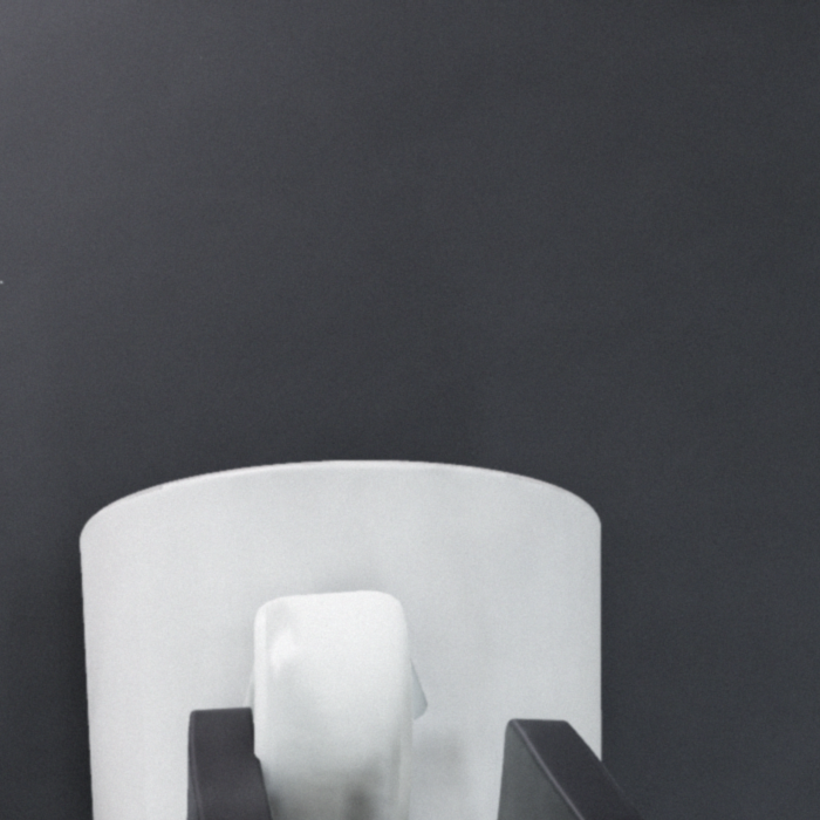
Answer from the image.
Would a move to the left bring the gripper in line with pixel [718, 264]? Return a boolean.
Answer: false
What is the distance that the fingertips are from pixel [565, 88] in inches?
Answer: about 8.0 inches
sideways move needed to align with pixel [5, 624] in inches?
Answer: left: 2.1 inches
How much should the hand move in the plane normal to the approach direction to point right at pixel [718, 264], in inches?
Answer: right: 3.9 inches / up: 1.9 inches
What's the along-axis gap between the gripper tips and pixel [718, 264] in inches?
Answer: about 5.9 inches
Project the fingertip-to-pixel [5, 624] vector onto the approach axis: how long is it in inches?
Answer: about 4.1 inches
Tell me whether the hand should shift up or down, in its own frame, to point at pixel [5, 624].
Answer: down
